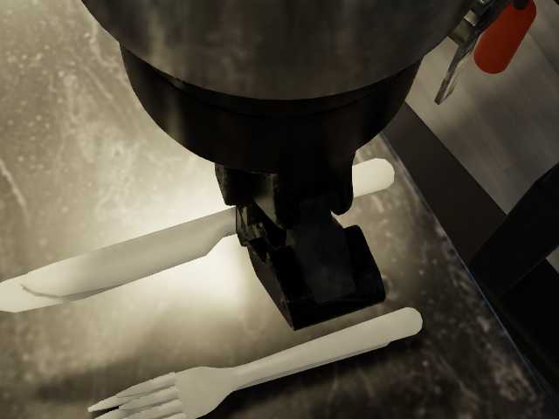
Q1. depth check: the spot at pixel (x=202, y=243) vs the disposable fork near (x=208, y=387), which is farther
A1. the disposable fork near (x=208, y=387)

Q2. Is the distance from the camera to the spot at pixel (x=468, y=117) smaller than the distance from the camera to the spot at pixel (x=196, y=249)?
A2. no

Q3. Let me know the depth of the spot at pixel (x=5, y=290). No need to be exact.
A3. around 35 centimetres

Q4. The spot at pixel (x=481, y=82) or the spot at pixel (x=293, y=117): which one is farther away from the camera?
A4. the spot at pixel (x=481, y=82)

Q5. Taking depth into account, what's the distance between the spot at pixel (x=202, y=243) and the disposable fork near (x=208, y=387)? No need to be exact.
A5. around 9 centimetres

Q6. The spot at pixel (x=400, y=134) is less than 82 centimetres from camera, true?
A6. no

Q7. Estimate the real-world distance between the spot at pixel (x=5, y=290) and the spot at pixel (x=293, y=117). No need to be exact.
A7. around 19 centimetres

